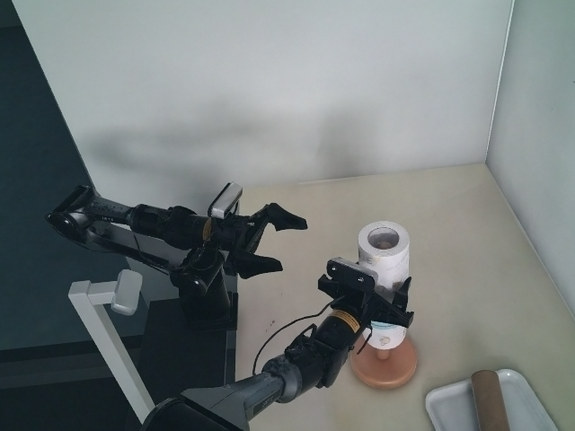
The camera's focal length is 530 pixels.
Along the camera's viewing axis, the spot at (420, 258) is 125.6 centimetres out.
Weighing the brown empty cardboard tube at (484, 391) against the spot at (241, 48) for camera distance, the nearer is the brown empty cardboard tube at (484, 391).
The camera depth at the spot at (433, 337) is 108.7 centimetres.
The image puts the spot at (289, 329) at a depth of 114.4 centimetres.
The 3D distance between the spot at (58, 377) and the brown empty cardboard tube at (484, 391) comes to 84.0 centimetres.
